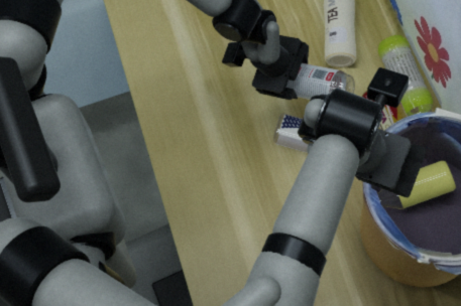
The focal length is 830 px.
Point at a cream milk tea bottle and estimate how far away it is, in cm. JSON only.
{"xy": [338, 9], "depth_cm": 174.5}
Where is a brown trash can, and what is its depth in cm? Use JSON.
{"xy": [412, 271], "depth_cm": 143.9}
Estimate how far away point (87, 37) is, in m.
1.98
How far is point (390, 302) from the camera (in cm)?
153.5
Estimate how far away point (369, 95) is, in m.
1.05
